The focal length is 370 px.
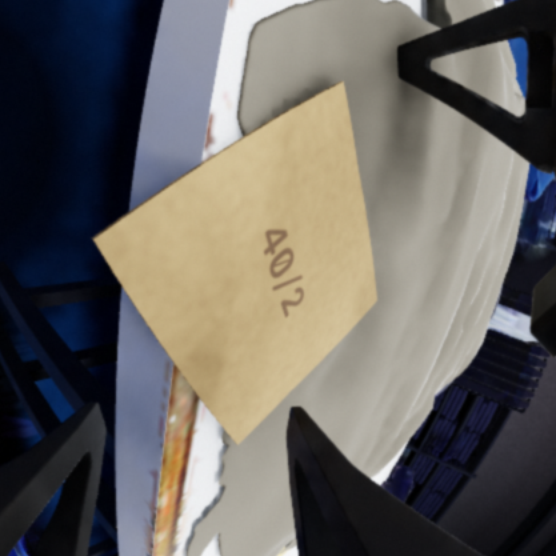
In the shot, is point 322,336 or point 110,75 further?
point 110,75

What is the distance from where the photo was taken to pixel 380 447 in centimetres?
29.4

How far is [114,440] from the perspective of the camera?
354mm

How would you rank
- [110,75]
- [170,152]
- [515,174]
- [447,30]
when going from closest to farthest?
[170,152], [447,30], [515,174], [110,75]

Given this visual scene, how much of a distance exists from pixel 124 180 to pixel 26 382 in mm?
574

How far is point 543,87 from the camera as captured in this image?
0.10m

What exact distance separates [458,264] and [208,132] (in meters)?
0.21

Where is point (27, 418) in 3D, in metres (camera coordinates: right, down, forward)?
(-0.718, 0.442, 0.867)

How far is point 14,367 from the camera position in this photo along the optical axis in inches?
24.76

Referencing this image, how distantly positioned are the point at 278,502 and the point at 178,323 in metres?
0.18

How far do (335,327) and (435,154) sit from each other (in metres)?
0.11

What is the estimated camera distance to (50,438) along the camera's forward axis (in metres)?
0.07

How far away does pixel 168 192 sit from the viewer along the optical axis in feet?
0.26

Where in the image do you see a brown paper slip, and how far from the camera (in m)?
[280,262], 0.119 m

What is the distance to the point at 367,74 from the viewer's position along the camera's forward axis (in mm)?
127

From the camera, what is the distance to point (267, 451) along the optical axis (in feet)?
0.56

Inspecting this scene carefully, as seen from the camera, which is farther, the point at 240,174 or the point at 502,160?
the point at 502,160

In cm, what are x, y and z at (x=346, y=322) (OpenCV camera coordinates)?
(3.1, 2.0, 16.5)
